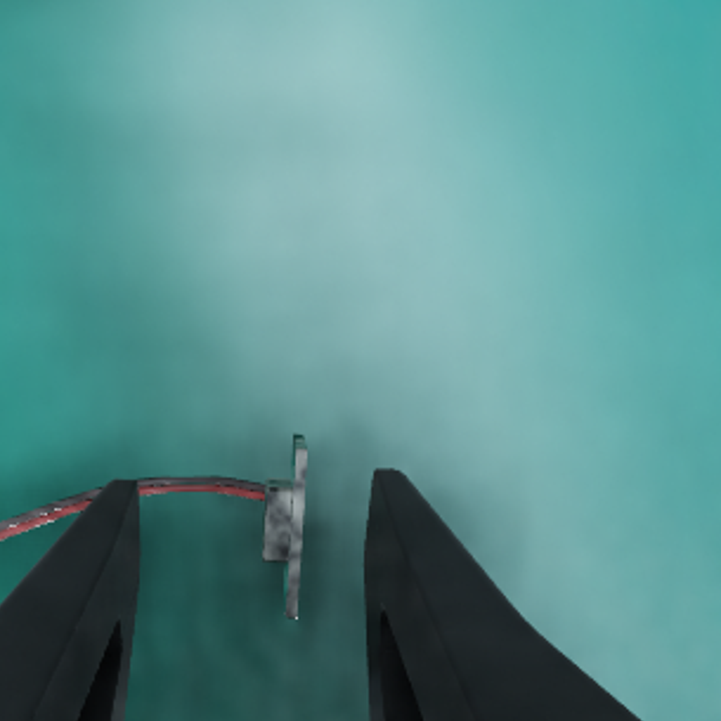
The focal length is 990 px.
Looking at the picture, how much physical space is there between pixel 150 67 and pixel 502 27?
0.05m

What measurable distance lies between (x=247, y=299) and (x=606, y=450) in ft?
0.18

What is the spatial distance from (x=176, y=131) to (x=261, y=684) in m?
0.08

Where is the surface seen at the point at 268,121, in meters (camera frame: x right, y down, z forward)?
(-0.013, -0.034, 0.136)

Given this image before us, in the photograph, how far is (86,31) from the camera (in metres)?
0.13

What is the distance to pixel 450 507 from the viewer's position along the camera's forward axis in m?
0.14

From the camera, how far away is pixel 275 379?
5.50 inches

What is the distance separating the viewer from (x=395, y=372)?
0.463 ft

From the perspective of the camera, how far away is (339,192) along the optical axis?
138 mm

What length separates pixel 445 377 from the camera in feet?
0.47

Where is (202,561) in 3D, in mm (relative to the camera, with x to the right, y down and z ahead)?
(-23, 28, 142)

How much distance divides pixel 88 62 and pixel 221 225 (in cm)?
3.0

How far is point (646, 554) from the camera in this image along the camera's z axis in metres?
0.15

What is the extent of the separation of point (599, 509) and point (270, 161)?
6.7 centimetres

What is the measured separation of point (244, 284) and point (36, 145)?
0.117 ft

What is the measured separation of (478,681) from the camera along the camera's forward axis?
71 millimetres

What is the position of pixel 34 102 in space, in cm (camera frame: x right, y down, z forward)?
(-4.6, -3.6, 13.3)

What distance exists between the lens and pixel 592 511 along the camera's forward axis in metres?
0.15
